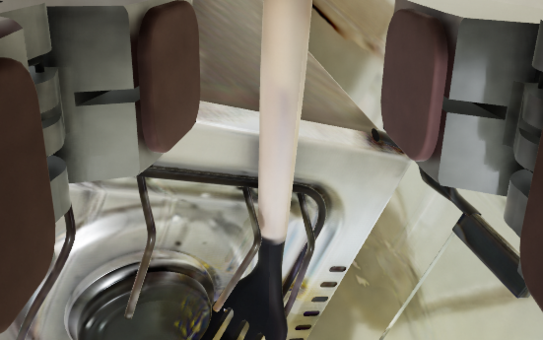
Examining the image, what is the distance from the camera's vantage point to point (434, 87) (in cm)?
10.8

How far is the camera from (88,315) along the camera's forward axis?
0.29m

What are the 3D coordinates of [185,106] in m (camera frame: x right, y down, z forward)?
(-0.019, -0.014, 0.131)

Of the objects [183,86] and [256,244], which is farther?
[256,244]

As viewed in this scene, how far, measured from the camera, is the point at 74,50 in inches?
4.04

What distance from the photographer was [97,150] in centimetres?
11.1

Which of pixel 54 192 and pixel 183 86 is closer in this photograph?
pixel 54 192

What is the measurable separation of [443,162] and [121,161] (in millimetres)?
63

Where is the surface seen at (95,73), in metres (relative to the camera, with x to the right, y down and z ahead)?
(-0.032, -0.018, 0.105)

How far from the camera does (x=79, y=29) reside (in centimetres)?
10.2

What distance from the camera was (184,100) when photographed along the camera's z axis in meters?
0.13

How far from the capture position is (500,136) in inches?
4.16

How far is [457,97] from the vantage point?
106 mm

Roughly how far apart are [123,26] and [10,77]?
0.04 m

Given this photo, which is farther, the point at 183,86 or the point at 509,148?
the point at 183,86

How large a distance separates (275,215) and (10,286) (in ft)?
0.72
